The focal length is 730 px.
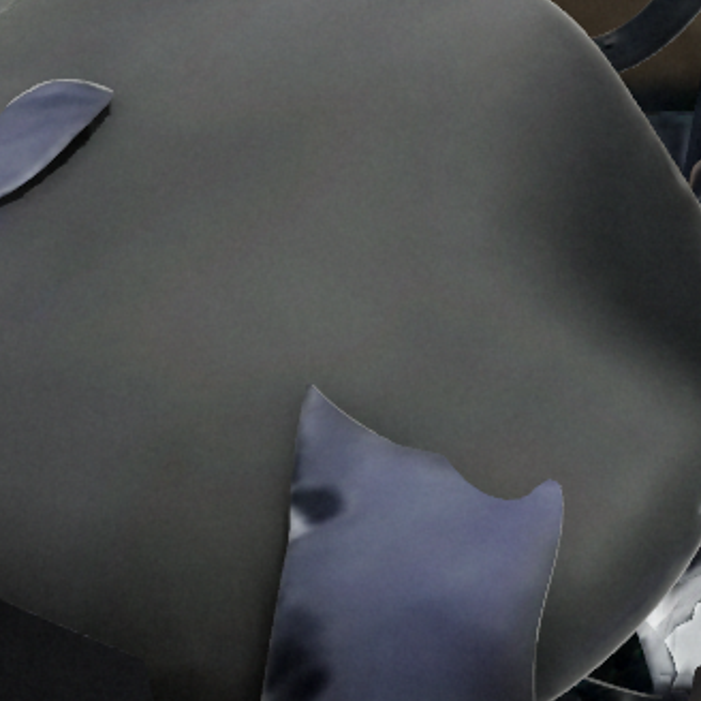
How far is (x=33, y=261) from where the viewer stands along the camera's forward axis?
0.684 feet

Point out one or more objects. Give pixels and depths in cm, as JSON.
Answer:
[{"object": "dark blue scrap", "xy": [400, 601], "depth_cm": 11.7}]

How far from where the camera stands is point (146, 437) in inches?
6.25

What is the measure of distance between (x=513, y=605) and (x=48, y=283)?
154 millimetres

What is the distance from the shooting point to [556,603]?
13.2 centimetres

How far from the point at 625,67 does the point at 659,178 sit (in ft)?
0.598

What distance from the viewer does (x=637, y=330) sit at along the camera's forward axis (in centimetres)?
17.4

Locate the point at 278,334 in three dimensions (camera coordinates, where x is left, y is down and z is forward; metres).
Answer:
(0.018, -0.004, 0.180)

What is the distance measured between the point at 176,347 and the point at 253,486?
0.047 meters

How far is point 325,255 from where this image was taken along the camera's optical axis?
201mm

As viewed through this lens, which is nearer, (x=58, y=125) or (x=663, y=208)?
(x=663, y=208)

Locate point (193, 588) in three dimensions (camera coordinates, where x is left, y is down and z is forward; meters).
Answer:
(0.030, 0.046, 0.133)

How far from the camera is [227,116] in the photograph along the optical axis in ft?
0.845

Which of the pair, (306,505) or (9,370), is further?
(9,370)

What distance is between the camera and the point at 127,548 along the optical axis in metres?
0.139

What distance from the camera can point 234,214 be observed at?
21.7 centimetres

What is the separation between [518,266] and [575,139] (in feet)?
0.225

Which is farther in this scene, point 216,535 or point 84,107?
point 84,107
